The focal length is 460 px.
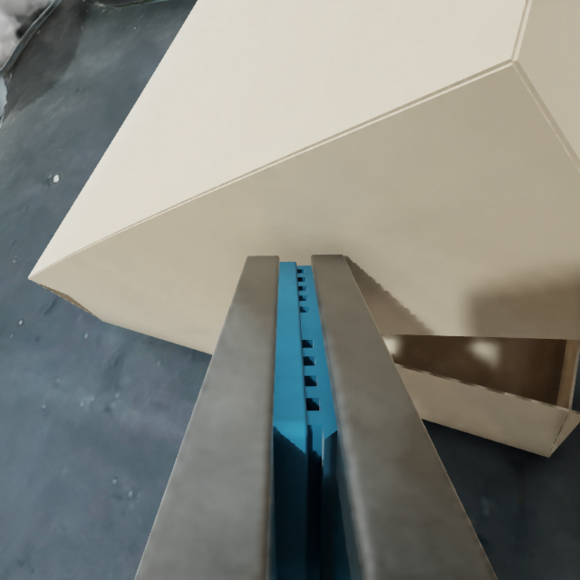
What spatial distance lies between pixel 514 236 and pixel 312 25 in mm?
55

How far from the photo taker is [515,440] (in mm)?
178

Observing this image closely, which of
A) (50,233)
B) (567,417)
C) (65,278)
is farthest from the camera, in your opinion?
(50,233)

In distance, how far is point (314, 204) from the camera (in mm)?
73

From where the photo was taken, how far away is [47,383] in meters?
0.273

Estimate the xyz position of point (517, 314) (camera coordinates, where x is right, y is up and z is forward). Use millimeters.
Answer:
(40, -4, 82)

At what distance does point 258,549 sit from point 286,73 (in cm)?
7.7

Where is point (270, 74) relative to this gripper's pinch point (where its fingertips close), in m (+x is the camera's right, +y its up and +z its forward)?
(-0.005, 0.046, 0.003)

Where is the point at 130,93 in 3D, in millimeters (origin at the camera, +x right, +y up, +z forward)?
(-131, 161, 382)

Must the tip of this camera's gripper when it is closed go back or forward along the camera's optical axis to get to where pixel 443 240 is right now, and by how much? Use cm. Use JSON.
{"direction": "back", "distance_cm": 1.7}

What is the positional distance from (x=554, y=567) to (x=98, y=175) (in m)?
0.247

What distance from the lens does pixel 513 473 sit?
0.599 feet

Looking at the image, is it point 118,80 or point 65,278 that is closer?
point 65,278

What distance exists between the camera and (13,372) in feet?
0.934

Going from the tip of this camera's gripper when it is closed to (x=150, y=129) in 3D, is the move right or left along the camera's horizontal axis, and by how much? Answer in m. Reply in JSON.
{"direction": "left", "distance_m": 0.050}

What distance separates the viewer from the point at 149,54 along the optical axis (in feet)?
1.311

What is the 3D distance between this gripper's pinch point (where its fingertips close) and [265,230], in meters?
0.017

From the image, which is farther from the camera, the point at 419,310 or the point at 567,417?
the point at 567,417

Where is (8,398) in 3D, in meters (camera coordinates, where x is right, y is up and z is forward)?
(-0.167, -0.064, 0.276)

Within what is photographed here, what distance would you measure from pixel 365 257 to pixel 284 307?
26 millimetres

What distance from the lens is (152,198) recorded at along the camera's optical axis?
11.0 centimetres

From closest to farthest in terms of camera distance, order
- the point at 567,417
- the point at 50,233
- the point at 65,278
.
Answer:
the point at 567,417 → the point at 65,278 → the point at 50,233

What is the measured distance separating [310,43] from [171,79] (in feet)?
0.425

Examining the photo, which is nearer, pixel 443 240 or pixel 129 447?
pixel 443 240

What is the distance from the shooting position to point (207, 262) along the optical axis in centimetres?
11.5

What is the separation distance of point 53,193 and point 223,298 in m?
0.277

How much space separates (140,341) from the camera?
0.873 feet
